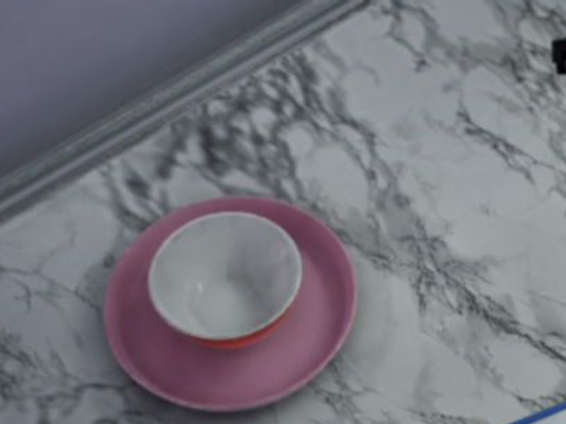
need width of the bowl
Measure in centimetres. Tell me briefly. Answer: Measured across, the bowl comes to 11.6cm.
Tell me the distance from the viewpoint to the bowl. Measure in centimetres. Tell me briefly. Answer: In this image, the depth of the bowl is roughly 109.8cm.
